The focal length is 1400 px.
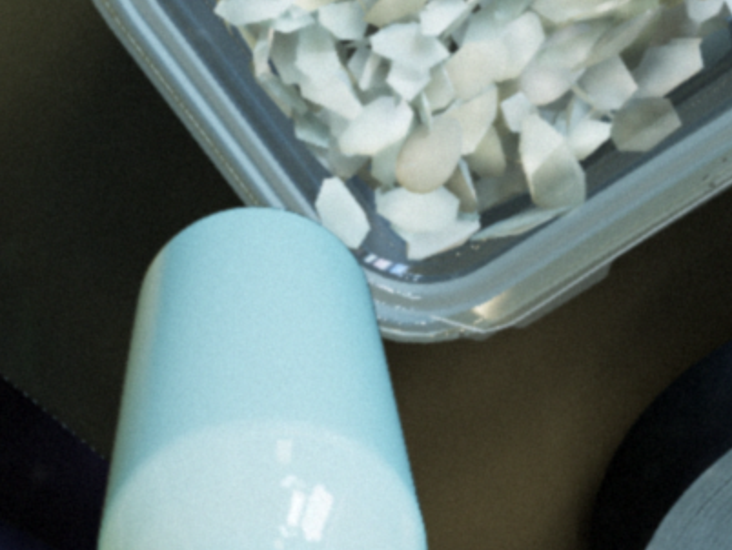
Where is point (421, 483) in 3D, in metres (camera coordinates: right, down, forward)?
(0.017, 0.064, 0.427)

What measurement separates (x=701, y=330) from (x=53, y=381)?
19.0cm

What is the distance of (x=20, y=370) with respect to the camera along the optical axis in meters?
0.406

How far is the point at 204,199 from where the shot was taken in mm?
390

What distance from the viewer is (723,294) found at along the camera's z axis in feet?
1.344

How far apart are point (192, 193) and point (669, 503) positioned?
15.5 centimetres

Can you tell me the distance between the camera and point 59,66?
0.374 meters

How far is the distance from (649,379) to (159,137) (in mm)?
159

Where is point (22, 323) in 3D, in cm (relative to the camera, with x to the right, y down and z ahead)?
(-10.0, 1.4, 40.0)

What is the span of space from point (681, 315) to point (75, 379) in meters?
0.177

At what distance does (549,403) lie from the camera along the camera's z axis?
42.0 cm

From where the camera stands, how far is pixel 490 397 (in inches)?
16.45

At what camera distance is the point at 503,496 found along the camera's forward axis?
0.430 meters

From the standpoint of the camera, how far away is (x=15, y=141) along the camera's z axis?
0.381 m
